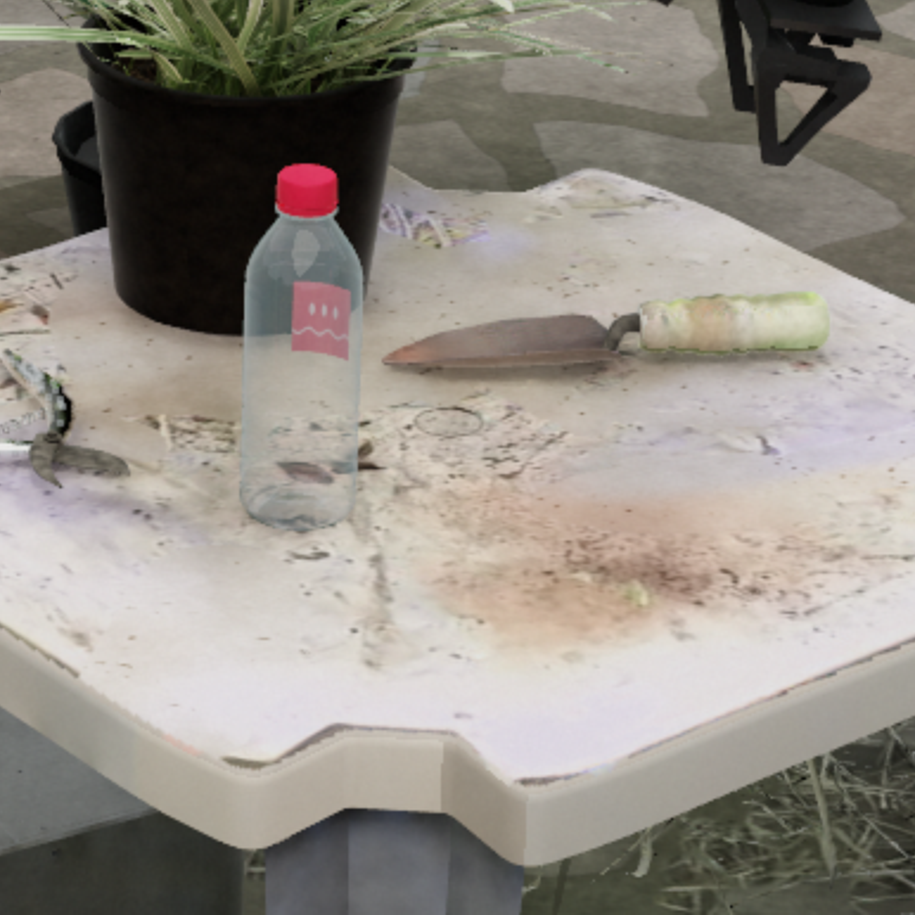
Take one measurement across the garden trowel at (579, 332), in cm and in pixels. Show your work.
Real size ≈ 23.9 cm
Endpoints: (419, 340), (829, 320)
Size in pixels = √((829 − 419)² + (340 − 320)²) = 410 px
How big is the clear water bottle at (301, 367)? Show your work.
Real size ≈ 17.2 cm
Endpoints: (296, 530), (306, 218)
Size in pixels = √((306 − 296)² + (530 − 218)²) = 312 px
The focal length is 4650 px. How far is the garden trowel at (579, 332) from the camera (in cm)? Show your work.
Distance from the camera = focal length × real size / size in pixels = 4650 × 23.9 / 410 = 271.1 cm
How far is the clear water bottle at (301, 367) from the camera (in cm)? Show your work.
Distance from the camera = focal length × real size / size in pixels = 4650 × 17.2 / 312 = 256.3 cm
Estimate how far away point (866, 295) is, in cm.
281.5
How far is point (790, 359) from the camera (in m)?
2.722
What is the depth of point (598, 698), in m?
2.324
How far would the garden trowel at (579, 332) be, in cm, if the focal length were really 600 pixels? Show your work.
Distance from the camera = focal length × real size / size in pixels = 600 × 23.9 / 410 = 35.0 cm
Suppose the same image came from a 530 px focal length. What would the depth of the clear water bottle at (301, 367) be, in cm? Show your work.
Distance from the camera = focal length × real size / size in pixels = 530 × 17.2 / 312 = 29.2 cm
